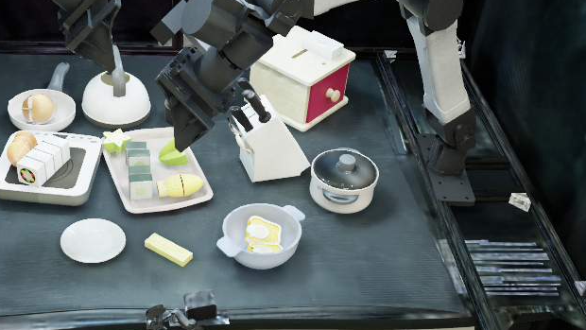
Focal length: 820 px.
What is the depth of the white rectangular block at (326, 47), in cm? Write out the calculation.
True size ≈ 7.9 cm
Edges: (303, 36), (341, 55)
Size in pixels = √((341 - 303)² + (55 - 36)²) = 42 px
Distance from the camera = focal length · true size / size in pixels = 820 · 7.9 / 42 = 154.2 cm
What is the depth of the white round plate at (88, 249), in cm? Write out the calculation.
True size ≈ 9.9 cm
Edges: (60, 240), (125, 240)
Size in pixels = 125 - 60 = 65 px
Distance from the camera = focal length · true size / size in pixels = 820 · 9.9 / 65 = 124.9 cm
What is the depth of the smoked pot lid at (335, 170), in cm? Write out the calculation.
True size ≈ 10.8 cm
Edges: (313, 170), (375, 170)
Size in pixels = 375 - 313 = 62 px
Distance from the camera = focal length · true size / size in pixels = 820 · 10.8 / 62 = 142.8 cm
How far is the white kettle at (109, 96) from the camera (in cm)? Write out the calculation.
True size ≈ 11.8 cm
Edges: (84, 114), (136, 77)
Size in pixels = √((136 - 84)² + (114 - 77)²) = 64 px
Distance from the camera = focal length · true size / size in pixels = 820 · 11.8 / 64 = 151.2 cm
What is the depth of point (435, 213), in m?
1.43
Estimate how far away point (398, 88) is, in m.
1.67
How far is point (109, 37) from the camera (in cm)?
117.9
